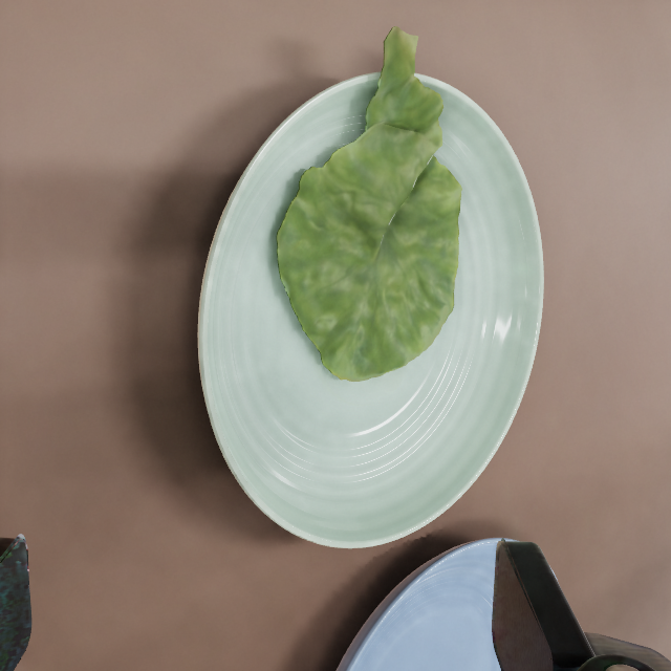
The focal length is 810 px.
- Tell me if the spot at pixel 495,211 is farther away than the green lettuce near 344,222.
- yes
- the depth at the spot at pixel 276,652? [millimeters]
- I'd estimate 361 millimeters.
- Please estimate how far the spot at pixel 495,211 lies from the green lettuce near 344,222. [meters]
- They're about 0.092 meters apart.
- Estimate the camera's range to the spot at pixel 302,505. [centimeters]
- Approximately 33.5 centimeters.
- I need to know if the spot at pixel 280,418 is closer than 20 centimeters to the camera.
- no
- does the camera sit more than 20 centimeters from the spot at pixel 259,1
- yes
